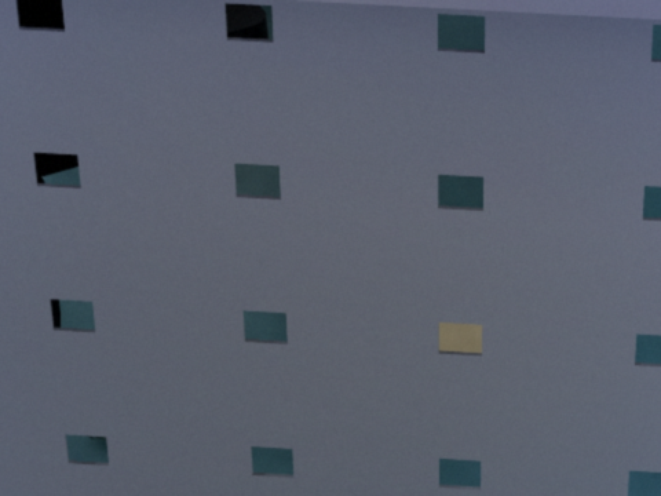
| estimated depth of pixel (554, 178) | 24 in |
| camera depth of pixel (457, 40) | 45 in |
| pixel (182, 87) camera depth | 23 in |
